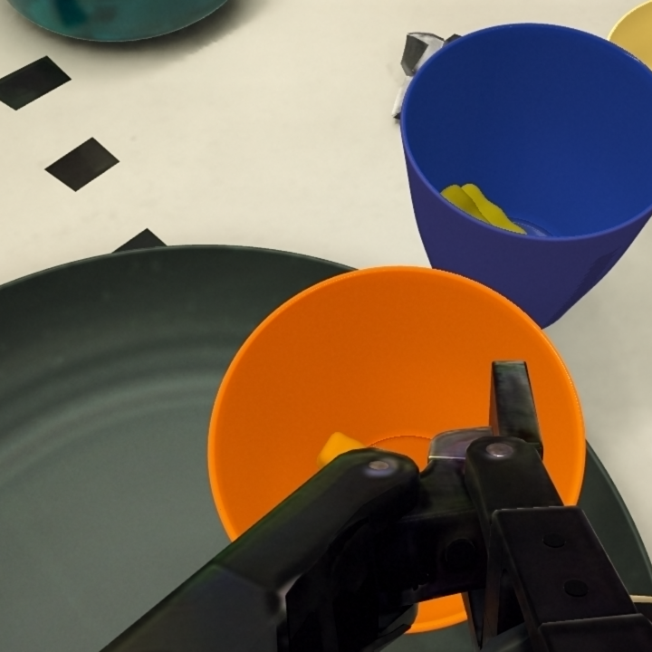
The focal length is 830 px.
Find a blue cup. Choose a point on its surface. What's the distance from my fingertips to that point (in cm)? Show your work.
Where the fingertips would meet: at (587, 407), depth ≈ 17.3 cm
Blue cup: at (557, 121), depth ≈ 27.0 cm
Ahead = object depth - fingertip depth = 27.0 - 17.3 = 9.7 cm
Right of the fingertips ≈ 1.0 cm
Down from the fingertips ≈ -8.4 cm
Distance = √(ahead² + right² + down²) = √(9.7² + 1.0² + (-8.4)²) = 12.9 cm
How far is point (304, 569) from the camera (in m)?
0.100
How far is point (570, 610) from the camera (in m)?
0.087
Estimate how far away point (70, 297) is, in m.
0.252
